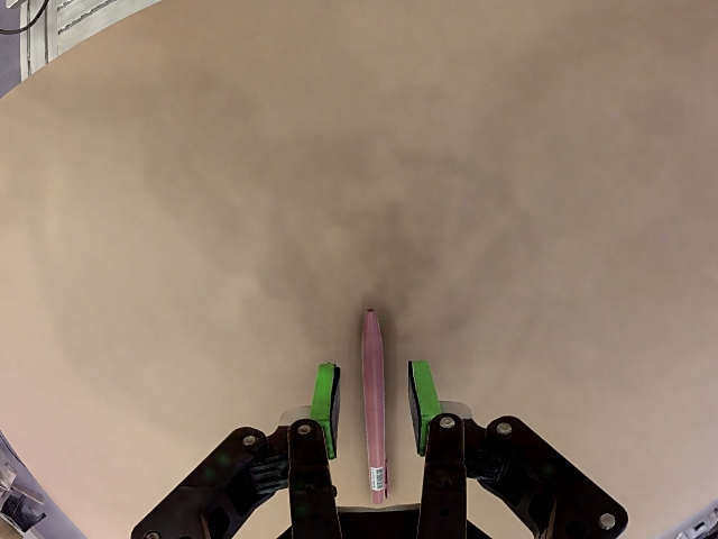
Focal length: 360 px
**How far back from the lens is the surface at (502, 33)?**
approximately 127 mm

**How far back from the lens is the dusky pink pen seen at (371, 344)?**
approximately 164 mm

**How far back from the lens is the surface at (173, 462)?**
approximately 211 mm

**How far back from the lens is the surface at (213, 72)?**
approximately 134 mm

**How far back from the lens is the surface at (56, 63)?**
approximately 126 mm

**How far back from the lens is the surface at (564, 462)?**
approximately 86 mm

